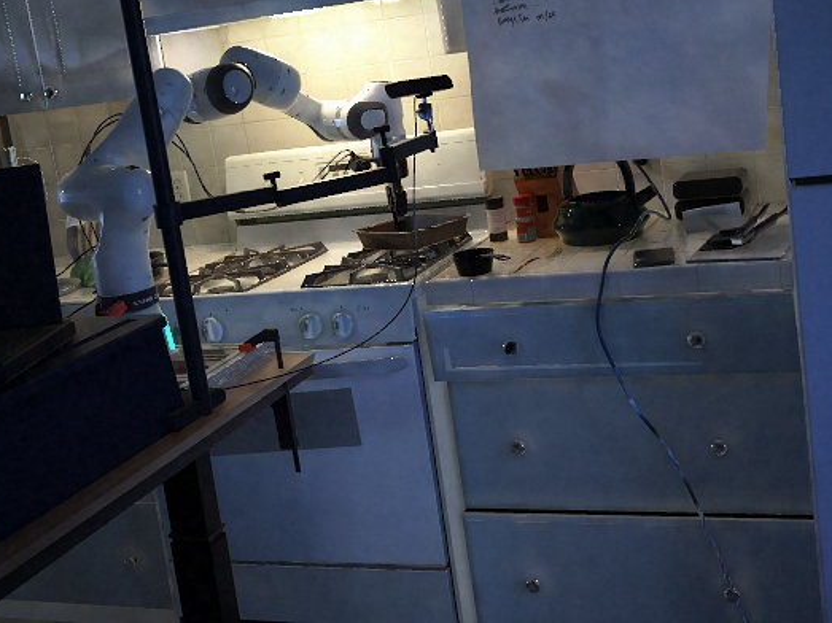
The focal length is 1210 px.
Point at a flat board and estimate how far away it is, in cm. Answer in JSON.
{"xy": [767, 247], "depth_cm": 239.0}
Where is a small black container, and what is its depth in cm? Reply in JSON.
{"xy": [473, 256], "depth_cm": 261.6}
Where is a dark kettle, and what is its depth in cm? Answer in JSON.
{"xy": [602, 228], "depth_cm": 261.6}
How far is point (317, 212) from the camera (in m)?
3.233
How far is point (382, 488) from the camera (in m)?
2.632
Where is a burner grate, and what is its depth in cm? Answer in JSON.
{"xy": [241, 259], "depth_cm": 308.4}
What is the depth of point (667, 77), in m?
2.560
